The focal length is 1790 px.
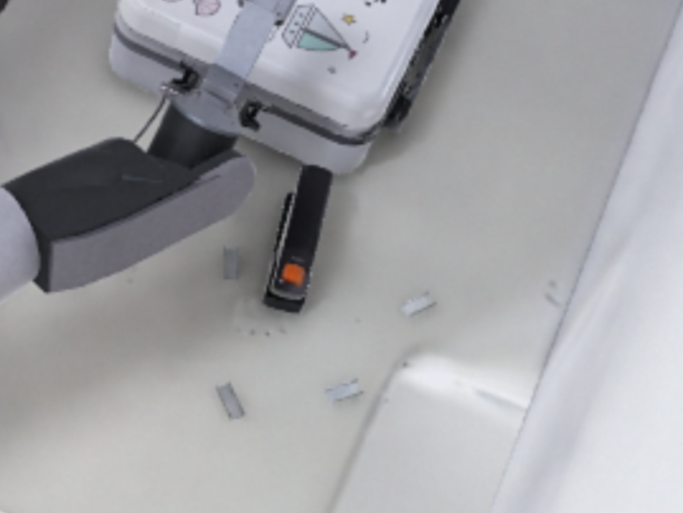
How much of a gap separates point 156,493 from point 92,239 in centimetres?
28.9

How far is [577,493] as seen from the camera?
112.8 centimetres

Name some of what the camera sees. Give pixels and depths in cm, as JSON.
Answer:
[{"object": "black stapler", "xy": [305, 217], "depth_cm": 156.7}]

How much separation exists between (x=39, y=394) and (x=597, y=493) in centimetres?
57.5

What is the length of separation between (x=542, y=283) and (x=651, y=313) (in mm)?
502

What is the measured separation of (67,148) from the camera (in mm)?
1625

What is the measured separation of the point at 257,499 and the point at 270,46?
0.409 meters

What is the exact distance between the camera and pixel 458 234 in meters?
1.684

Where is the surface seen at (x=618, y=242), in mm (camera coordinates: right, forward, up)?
(228, 1513, 12)

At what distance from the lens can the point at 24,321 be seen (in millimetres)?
1510

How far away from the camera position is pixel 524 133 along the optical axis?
1.778 metres

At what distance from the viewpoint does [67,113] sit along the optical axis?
164.9 centimetres

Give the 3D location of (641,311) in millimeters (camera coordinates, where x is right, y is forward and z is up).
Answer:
(199, 1221, -36)

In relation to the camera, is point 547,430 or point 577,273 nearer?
point 547,430

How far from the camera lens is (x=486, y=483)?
1538 millimetres

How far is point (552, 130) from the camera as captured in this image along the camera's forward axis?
178.9 cm
